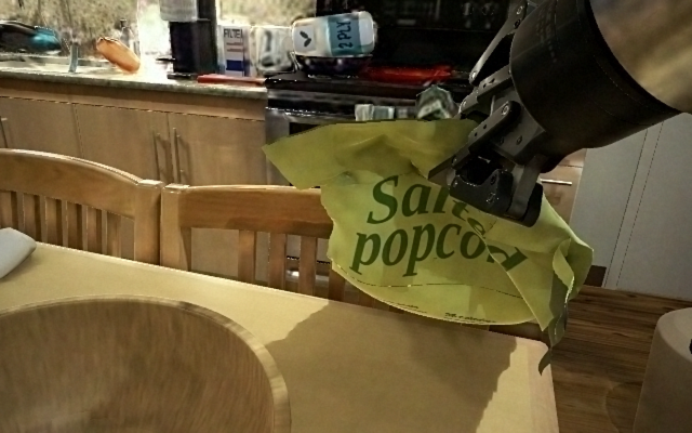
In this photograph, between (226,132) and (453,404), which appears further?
(226,132)

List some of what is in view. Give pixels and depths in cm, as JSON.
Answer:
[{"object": "chair", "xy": [64, 182], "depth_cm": 77.9}]

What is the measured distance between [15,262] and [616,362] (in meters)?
1.851

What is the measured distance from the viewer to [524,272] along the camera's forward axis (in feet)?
1.299

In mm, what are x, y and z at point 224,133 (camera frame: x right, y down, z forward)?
(-441, -300, 1793)

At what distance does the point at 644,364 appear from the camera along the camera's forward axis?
1.765m

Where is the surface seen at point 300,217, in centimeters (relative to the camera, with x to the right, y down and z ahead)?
(-6.4, 0.1, 68.9)

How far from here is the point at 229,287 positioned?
0.651 m

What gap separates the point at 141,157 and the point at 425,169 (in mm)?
1756

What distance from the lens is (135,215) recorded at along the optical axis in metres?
0.707

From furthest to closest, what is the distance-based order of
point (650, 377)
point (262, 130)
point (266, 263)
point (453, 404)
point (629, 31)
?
point (266, 263), point (262, 130), point (650, 377), point (453, 404), point (629, 31)

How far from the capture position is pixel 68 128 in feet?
6.396

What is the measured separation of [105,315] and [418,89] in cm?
128.0

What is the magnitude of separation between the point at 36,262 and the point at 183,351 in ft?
1.434

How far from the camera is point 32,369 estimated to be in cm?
37.2

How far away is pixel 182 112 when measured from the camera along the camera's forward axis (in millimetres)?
1805

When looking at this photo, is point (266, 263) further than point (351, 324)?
Yes

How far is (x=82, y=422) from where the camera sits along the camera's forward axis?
1.238 feet
